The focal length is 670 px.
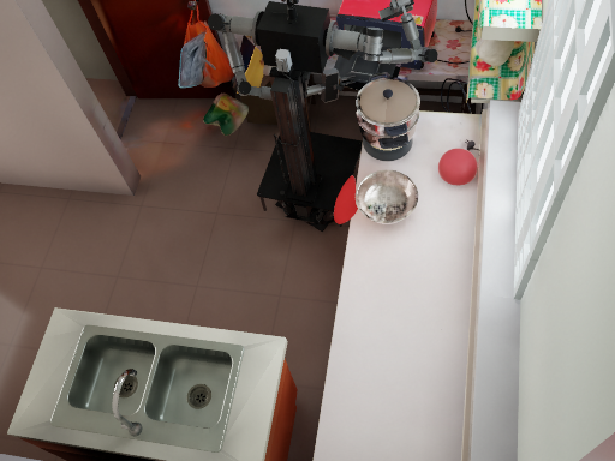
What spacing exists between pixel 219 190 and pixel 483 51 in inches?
72.70

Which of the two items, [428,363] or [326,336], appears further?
[326,336]

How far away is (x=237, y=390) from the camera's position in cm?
281.5

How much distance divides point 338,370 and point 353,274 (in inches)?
17.77

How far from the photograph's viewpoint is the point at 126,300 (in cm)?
392.2

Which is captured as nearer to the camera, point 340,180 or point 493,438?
point 493,438

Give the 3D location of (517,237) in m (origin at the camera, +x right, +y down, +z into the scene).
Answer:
(0.854, 0.027, 2.726)

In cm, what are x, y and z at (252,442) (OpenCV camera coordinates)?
(-22.1, 85.6, 270.3)

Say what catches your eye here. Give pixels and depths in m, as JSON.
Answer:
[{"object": "metal basin", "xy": [393, 196], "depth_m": 3.203}, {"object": "steamer tier", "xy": [372, 129], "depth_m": 3.097}, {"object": "green packet", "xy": [222, 106], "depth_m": 4.131}, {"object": "steamer lid", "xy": [389, 93], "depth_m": 3.048}, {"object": "grey pouch", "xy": [191, 48], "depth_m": 3.951}]

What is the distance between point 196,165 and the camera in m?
4.359

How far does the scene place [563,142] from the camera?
1.989 metres

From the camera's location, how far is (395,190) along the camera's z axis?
10.545ft

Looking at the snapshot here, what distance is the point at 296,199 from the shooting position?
3755 mm

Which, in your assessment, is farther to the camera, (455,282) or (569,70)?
(455,282)

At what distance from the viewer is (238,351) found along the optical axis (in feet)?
9.511

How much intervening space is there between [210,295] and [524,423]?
207.1 centimetres

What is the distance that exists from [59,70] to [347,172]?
1.611 meters

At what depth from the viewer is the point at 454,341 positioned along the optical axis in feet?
9.261
